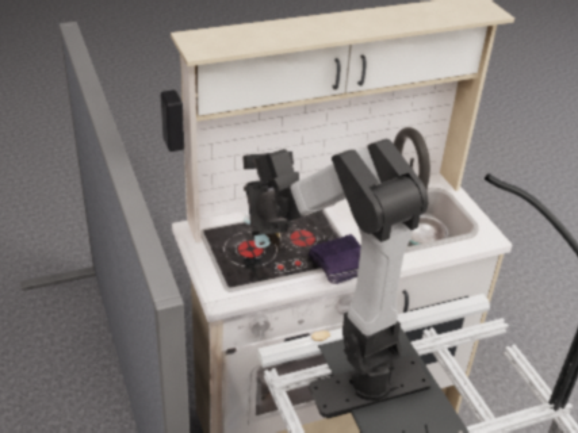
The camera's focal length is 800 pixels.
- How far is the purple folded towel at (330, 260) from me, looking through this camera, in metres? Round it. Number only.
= 1.6
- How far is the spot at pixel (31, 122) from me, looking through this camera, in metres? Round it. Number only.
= 3.1
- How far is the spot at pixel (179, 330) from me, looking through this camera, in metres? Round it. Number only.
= 1.3
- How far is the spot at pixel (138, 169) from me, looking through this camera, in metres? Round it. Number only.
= 2.9
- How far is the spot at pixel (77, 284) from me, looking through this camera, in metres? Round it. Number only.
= 2.4
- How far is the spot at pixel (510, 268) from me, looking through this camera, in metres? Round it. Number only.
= 2.6
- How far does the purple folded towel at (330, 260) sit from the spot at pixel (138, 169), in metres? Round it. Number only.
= 1.5
